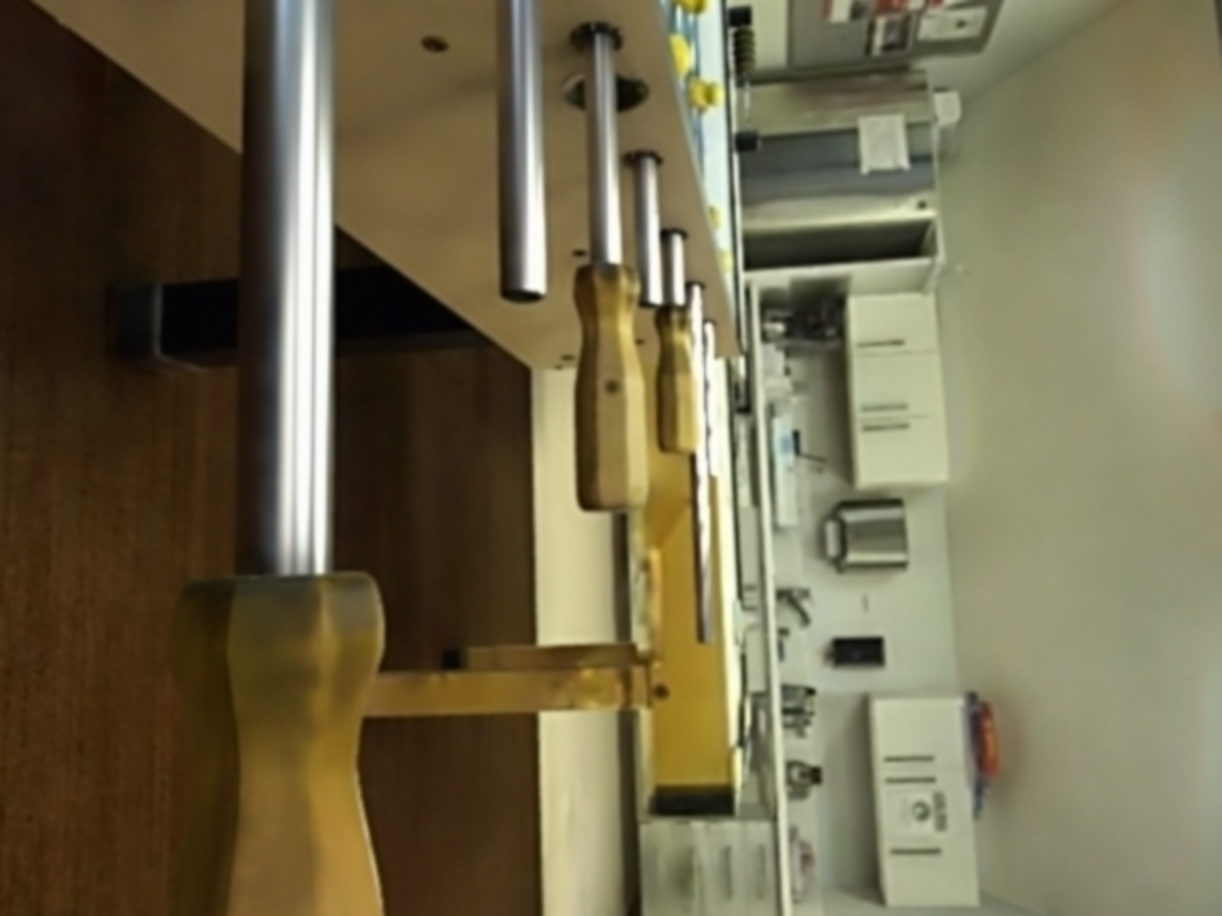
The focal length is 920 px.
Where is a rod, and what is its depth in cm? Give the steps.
Position in the image: (679, 353)
Edges: (672, 234), (679, 453)
Size in the image = √((679 − 672)² + (453 − 234)²) = 219 px
Real size ≈ 18.7 cm
Distance = focal length × real size ÷ size in the image = 920 × 18.7 ÷ 219 = 78.6 cm
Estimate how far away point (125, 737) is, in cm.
122.7
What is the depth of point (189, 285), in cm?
124.9
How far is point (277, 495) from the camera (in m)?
0.15
